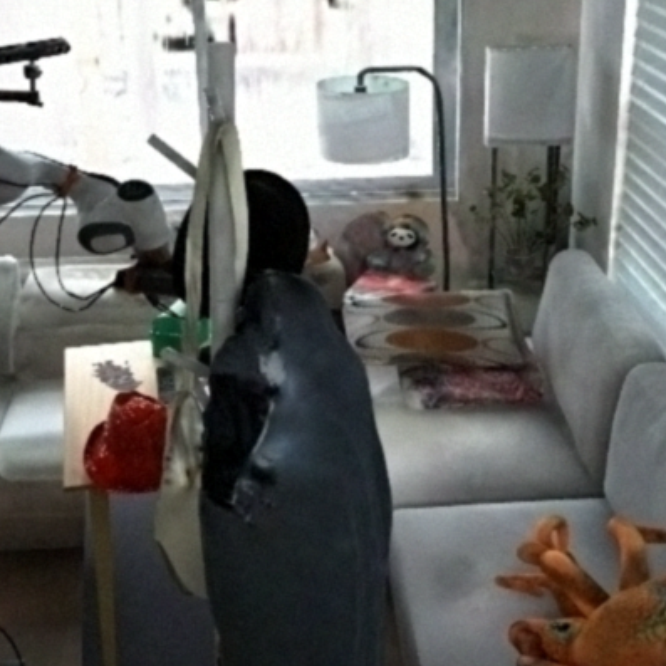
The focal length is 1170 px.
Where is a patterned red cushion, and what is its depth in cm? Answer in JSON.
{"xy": [492, 379], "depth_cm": 341.2}
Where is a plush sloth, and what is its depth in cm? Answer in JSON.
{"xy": [393, 260], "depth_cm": 396.9}
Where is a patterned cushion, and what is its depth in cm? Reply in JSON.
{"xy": [475, 336], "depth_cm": 344.1}
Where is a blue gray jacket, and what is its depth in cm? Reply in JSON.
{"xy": [292, 566], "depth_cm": 169.9}
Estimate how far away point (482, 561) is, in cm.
271.6
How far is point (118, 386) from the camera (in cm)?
242.3
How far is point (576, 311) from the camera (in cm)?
337.1
